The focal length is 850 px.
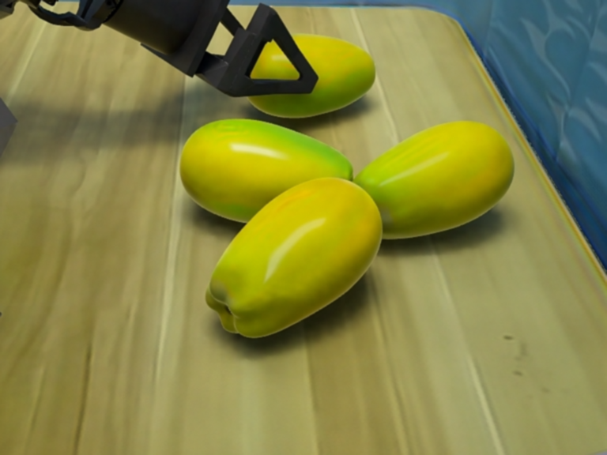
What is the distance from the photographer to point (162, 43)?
23.97 inches

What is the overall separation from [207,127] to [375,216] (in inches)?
5.27

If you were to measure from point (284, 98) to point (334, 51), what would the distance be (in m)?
0.06

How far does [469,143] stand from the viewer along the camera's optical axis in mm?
538

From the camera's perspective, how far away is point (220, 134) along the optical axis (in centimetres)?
53.6

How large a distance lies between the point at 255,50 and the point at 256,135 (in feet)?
0.29

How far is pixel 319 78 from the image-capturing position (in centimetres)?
65.9

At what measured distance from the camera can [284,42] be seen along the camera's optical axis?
608 millimetres

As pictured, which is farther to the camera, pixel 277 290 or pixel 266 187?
pixel 266 187

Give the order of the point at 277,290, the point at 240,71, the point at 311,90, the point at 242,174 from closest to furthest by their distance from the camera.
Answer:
the point at 277,290
the point at 242,174
the point at 240,71
the point at 311,90

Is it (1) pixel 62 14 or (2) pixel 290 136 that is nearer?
(2) pixel 290 136

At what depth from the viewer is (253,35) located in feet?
1.93

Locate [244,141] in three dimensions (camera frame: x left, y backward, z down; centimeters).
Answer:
(3.7, -53.0, -5.3)

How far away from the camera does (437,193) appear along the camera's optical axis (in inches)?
20.79

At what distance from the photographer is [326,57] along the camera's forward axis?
66.2cm

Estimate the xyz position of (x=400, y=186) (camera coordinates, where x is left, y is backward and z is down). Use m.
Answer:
(-0.060, -0.526, -0.025)

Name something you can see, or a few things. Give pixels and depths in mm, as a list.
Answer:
- yellow papaya (299, 275): 450 mm

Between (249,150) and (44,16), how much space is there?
187mm
